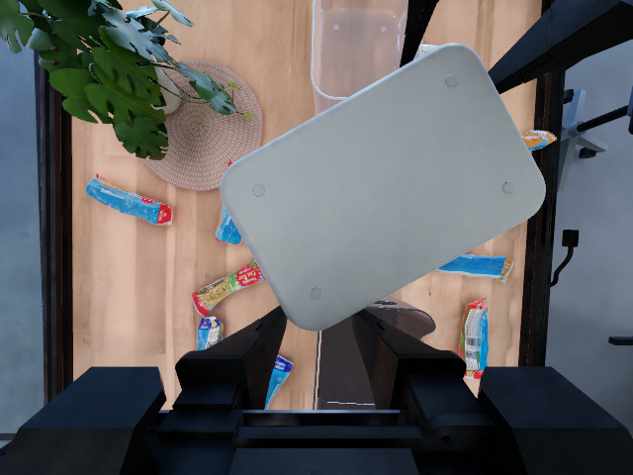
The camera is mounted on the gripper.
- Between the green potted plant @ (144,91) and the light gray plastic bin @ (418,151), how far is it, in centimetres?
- That's roughly 26.9cm.
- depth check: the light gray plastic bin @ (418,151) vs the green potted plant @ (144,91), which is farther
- The green potted plant is deeper.
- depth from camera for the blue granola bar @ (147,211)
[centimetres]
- Close to 27.2cm.
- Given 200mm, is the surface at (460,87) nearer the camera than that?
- Yep
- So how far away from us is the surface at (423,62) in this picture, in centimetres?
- That's 11.1cm.
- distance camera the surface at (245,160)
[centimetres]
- 11.3cm from the camera.
